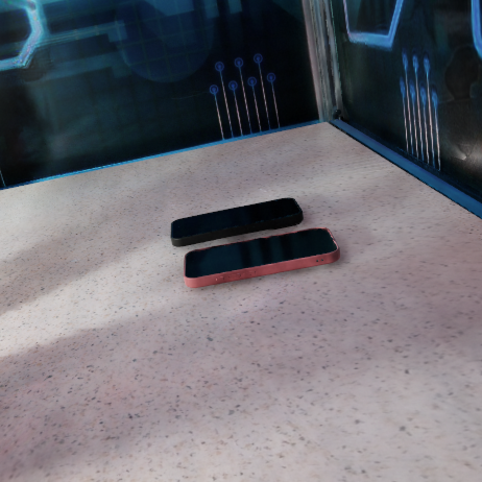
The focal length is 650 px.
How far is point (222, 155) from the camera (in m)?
1.093
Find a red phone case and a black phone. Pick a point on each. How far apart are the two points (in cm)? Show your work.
Red phone case: at (247, 274), depth ≈ 60.6 cm
Black phone: at (306, 240), depth ≈ 64.4 cm
Difference in the image plane ≈ 6.8 cm
Depth difference = 64.4 − 60.6 = 3.8 cm
Distance = √(difference in the image plane² + depth difference²) = √(6.8² + 3.8²) = 7.8 cm
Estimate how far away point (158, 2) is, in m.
1.161
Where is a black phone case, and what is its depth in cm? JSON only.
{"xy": [192, 241], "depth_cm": 71.8}
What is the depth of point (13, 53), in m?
1.171
